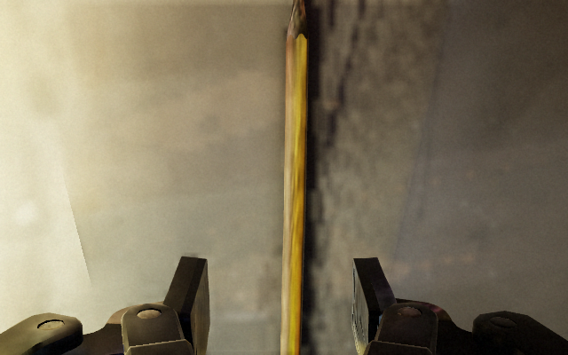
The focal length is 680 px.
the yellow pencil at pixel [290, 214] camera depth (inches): 9
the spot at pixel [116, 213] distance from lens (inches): 10
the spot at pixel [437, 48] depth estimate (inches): 9
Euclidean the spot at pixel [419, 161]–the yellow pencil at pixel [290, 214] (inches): 2
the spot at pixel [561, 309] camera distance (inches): 10
